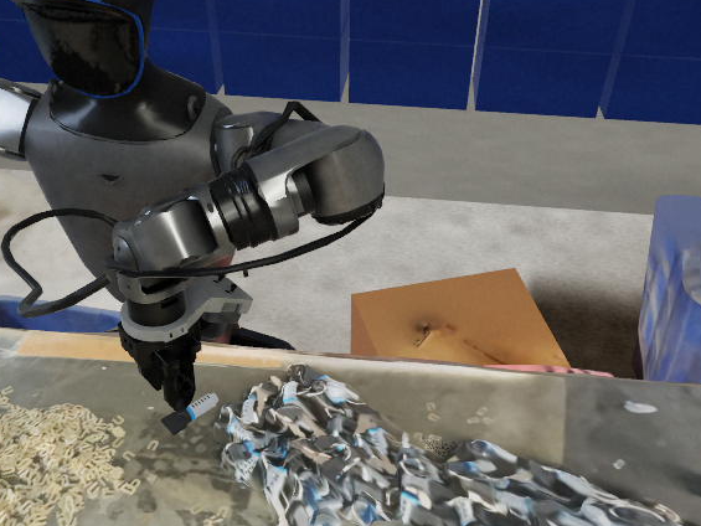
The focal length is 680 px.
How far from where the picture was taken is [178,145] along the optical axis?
689mm

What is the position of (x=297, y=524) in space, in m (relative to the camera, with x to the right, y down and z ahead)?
(-0.047, 0.229, 0.597)

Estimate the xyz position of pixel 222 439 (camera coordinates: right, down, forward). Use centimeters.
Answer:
(-12.7, 17.5, 67.5)

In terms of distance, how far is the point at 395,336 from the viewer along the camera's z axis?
1.630 m

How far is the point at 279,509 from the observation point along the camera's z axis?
61.2 cm

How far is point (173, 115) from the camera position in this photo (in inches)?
27.33

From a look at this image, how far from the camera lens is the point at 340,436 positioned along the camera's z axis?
26.18 inches

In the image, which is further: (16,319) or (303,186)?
(16,319)

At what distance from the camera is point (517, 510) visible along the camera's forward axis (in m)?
0.597

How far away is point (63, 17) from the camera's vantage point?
58.1 centimetres

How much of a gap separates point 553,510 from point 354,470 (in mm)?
179

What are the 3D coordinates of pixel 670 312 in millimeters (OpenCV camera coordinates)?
(539, 83, 1139)

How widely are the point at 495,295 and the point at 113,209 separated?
1.211 m

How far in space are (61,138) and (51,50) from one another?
0.110 metres

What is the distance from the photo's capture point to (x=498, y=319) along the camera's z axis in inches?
66.20

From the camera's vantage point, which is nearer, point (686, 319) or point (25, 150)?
point (25, 150)

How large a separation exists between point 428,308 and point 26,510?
3.970ft

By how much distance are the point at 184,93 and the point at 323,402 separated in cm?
34.9

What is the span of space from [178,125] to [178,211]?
225mm

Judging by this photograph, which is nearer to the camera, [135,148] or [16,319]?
[135,148]

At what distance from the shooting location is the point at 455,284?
1.784m

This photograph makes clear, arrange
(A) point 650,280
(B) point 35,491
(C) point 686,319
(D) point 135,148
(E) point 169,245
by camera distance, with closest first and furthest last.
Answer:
(E) point 169,245
(B) point 35,491
(D) point 135,148
(C) point 686,319
(A) point 650,280

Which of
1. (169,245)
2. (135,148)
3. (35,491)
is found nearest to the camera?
(169,245)
